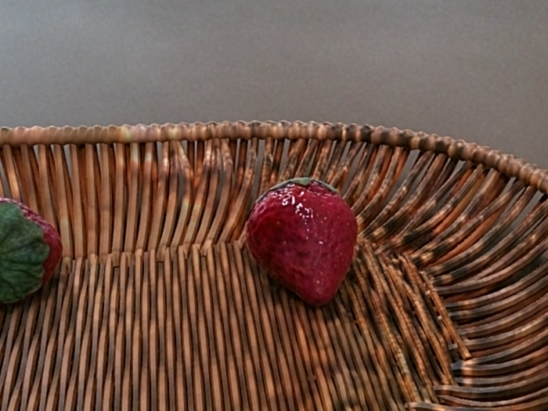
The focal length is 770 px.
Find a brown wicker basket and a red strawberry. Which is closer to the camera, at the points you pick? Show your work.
Brown wicker basket: pixel (188, 396), depth ≈ 19.3 cm
Red strawberry: pixel (300, 250), depth ≈ 21.7 cm
Depths: 19.3 < 21.7
Closer to the camera: brown wicker basket
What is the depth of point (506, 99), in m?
0.39
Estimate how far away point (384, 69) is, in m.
0.42
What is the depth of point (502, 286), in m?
0.25
